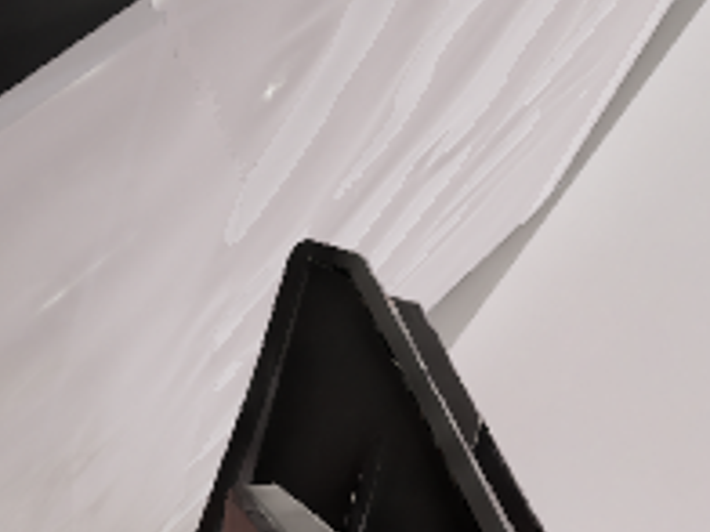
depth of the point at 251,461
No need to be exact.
~21 centimetres
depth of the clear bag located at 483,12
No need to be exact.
~22 centimetres
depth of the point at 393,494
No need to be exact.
~21 centimetres
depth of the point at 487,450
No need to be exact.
~29 centimetres
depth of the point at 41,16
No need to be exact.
~11 centimetres
